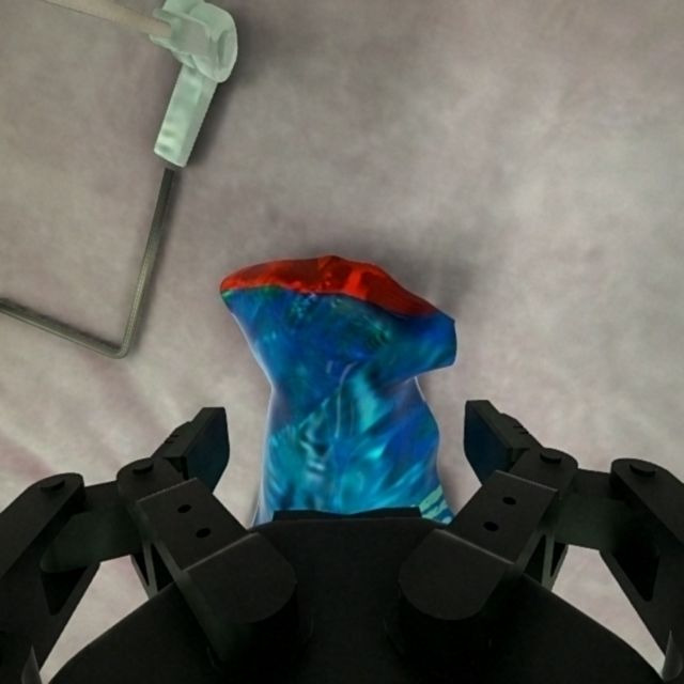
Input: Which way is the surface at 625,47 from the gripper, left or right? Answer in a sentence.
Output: For alignment with the surface at 625,47, the direction of travel is right.
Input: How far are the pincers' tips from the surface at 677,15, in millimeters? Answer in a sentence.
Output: From the fingertips, the distance to the surface at 677,15 comes to 211 millimeters.
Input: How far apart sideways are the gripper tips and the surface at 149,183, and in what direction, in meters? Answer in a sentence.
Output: Seen from the wrist camera, the surface at 149,183 is offset from the fingertips by 0.088 meters left.
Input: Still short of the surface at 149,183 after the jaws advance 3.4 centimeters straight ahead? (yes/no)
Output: Yes
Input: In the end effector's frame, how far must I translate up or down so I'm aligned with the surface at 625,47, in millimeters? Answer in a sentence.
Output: The gripper's vertical error to the surface at 625,47, expressed in its own frame, is 143 millimeters up.
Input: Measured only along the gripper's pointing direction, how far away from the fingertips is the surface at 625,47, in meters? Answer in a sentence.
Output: Along the tool axis, the surface at 625,47 sits beyond the tool tip by 0.052 meters.
